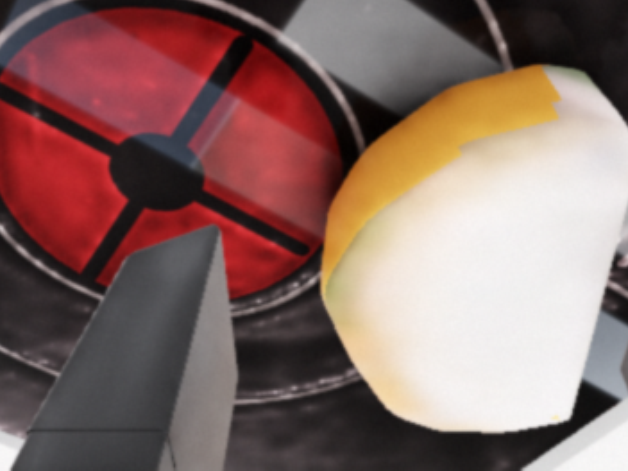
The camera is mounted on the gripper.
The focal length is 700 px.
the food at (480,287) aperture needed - 39 mm
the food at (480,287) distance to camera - 95 mm
